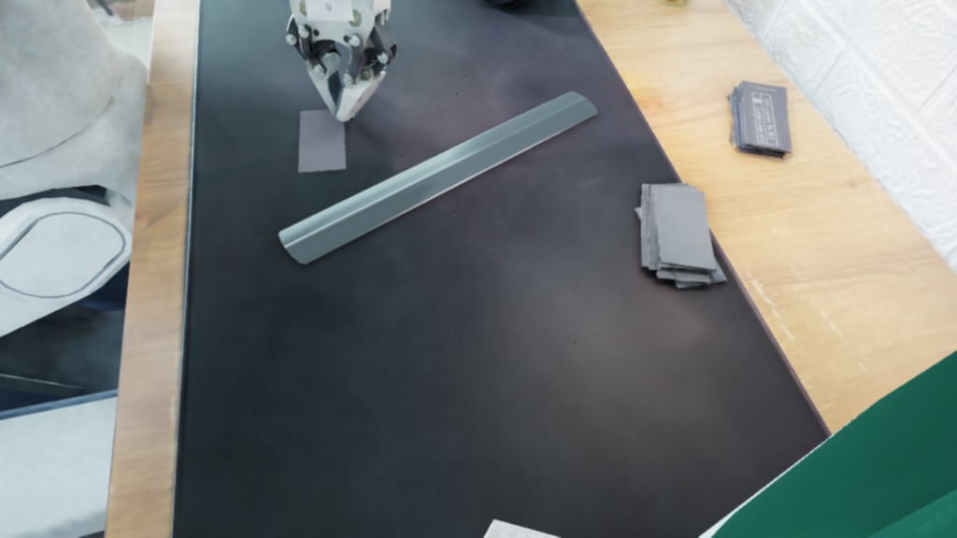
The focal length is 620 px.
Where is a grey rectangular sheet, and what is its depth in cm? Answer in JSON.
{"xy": [318, 131], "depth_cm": 54.7}
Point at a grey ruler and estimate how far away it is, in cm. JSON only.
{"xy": [465, 161], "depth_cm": 53.0}
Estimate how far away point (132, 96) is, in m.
0.645
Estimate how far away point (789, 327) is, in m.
0.451
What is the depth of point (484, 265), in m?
0.469
